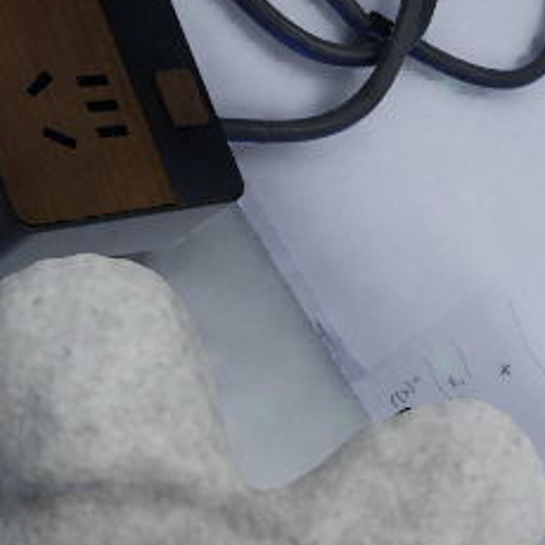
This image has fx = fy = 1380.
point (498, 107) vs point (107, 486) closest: point (107, 486)
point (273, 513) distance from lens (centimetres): 11.0
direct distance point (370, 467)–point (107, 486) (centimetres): 2.1
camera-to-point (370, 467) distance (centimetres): 11.0
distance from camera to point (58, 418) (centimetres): 10.6
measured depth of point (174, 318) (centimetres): 11.0
